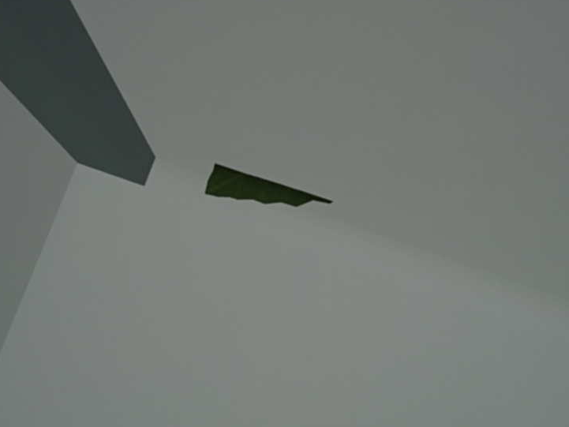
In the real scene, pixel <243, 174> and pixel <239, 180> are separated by 4 mm, point to point.
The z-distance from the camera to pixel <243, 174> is 497 mm.
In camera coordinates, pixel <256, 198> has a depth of 489 mm.
